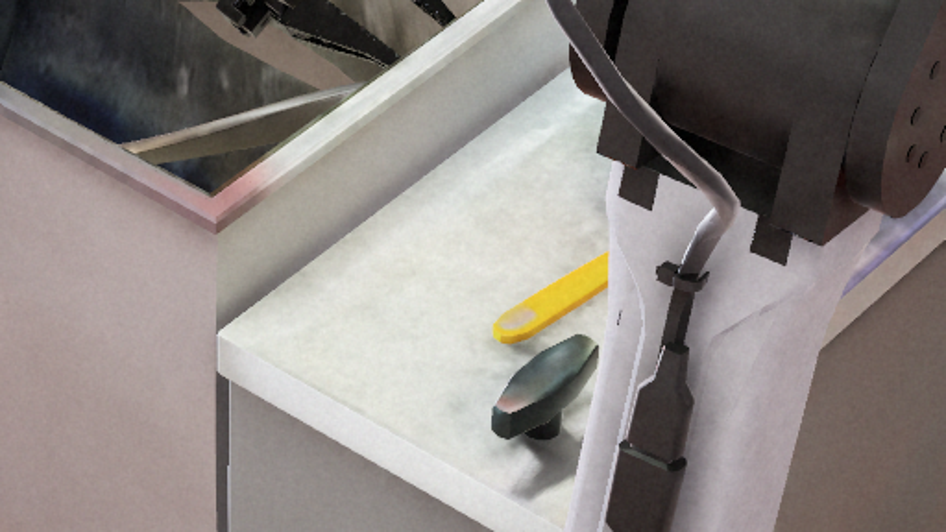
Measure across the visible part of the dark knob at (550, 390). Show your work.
Actual span ≈ 2.5 cm
Opposite edges: (516, 371), (571, 402)
Span in the image = √((571 − 516)² + (402 − 371)²) = 63 px
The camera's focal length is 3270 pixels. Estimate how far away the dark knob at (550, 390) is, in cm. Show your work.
Distance = focal length × actual span / span in the image = 3270 × 2.5 / 63 = 129.8 cm
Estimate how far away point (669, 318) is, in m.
0.85
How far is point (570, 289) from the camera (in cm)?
135.6
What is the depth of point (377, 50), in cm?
156.9
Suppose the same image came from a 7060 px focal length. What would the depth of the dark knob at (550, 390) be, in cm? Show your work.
Distance = focal length × actual span / span in the image = 7060 × 2.5 / 63 = 280.2 cm
